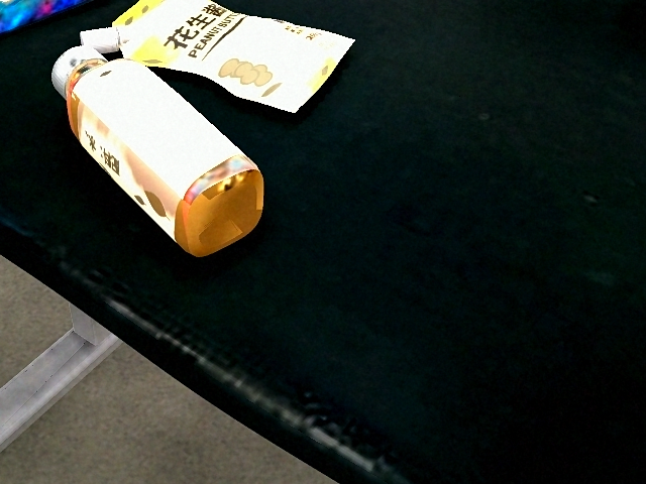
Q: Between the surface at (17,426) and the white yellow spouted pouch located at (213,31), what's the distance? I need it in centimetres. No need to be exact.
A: 79 cm
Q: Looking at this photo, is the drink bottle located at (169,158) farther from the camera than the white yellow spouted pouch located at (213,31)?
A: No
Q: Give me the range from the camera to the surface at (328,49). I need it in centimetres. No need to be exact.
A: 69 cm
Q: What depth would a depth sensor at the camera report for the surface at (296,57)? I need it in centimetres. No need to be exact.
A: 67 cm
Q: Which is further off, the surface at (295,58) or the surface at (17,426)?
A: The surface at (17,426)
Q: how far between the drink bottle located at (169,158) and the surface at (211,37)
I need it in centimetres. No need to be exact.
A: 19 cm
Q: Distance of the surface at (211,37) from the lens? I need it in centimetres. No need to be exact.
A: 68 cm
